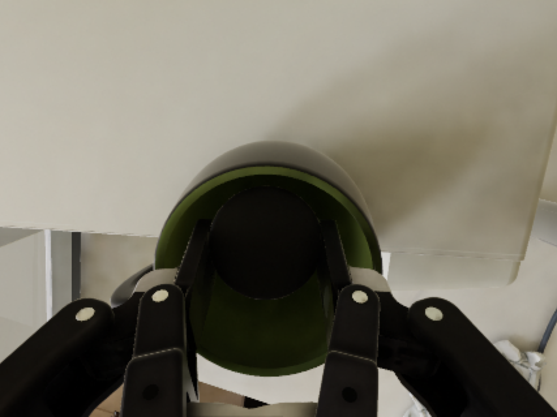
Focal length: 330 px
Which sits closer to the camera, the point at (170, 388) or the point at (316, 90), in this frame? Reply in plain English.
The point at (170, 388) is the nearer one.
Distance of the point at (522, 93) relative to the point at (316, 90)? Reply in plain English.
~5.3 inches
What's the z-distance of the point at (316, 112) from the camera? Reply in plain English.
8.7 inches.
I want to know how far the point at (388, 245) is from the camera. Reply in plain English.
Looks like 9.5 inches.
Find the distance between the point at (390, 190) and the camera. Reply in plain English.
Estimated at 9.2 inches.
